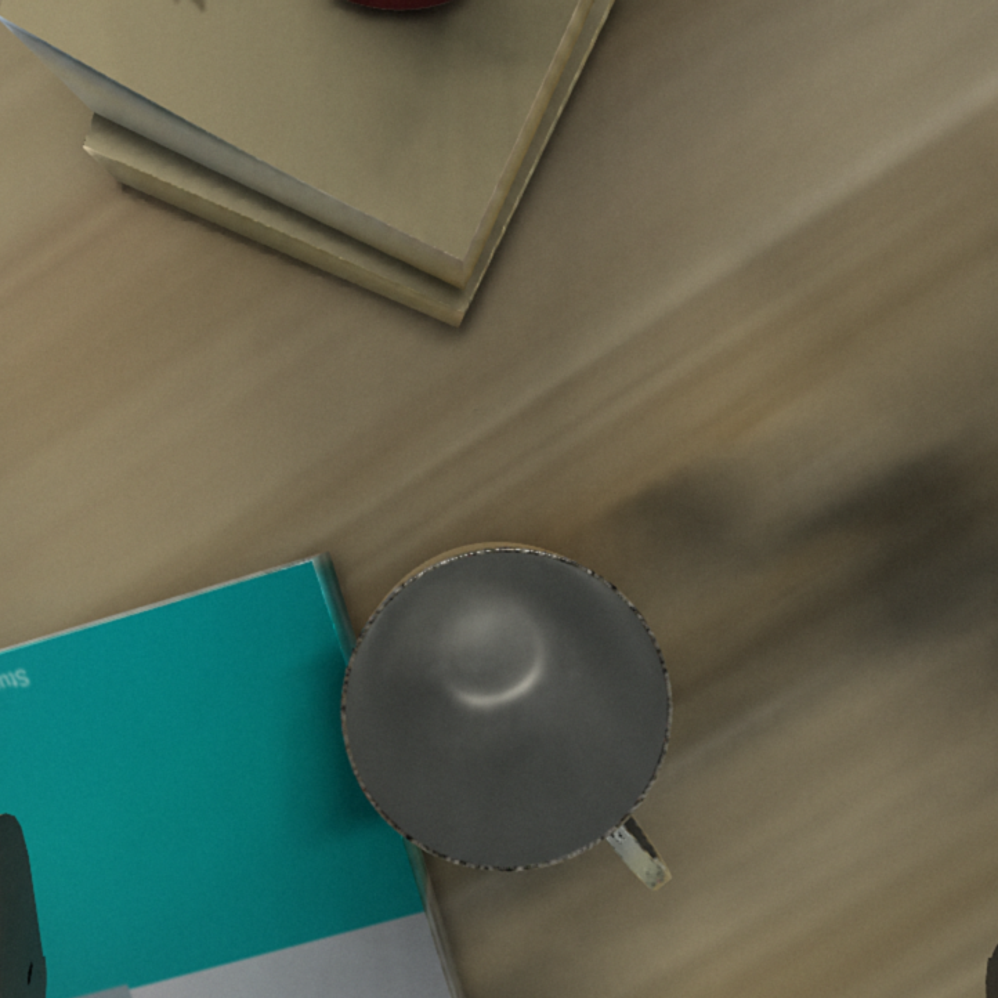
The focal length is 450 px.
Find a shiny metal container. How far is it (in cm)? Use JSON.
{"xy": [496, 694], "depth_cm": 16.4}
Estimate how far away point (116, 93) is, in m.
0.122
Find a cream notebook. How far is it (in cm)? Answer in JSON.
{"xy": [159, 172], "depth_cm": 14.2}
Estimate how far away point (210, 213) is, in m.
0.152
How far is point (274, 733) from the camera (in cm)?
15.0
